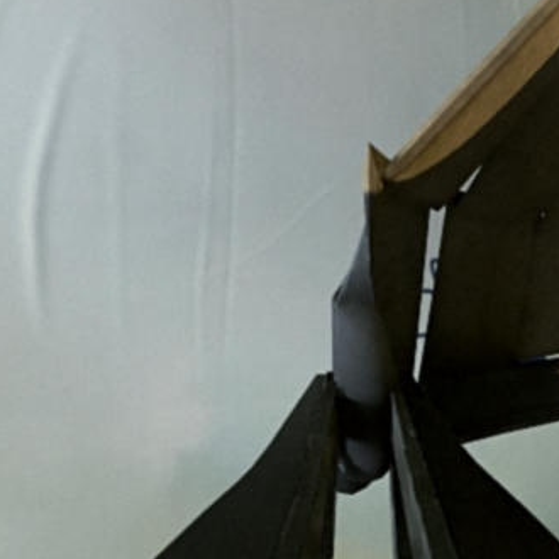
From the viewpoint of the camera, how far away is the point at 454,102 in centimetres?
7.8

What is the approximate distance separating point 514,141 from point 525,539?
0.435ft

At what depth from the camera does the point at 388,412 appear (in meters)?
0.079

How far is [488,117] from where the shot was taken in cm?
9.6

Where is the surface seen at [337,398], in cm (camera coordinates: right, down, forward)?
(1.5, 2.5, 8.9)

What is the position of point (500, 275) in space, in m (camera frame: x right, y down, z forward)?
(0.105, -0.003, 0.165)

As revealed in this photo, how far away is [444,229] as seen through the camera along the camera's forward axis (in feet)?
0.461

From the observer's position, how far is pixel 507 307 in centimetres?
17.4

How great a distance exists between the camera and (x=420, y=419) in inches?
2.67

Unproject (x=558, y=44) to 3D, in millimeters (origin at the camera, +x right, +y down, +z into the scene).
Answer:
(79, -66, 91)

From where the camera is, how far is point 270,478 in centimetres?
5.9

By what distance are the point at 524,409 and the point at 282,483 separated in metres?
0.078

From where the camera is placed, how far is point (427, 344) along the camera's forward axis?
14.7 centimetres

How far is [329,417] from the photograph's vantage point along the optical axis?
74 millimetres
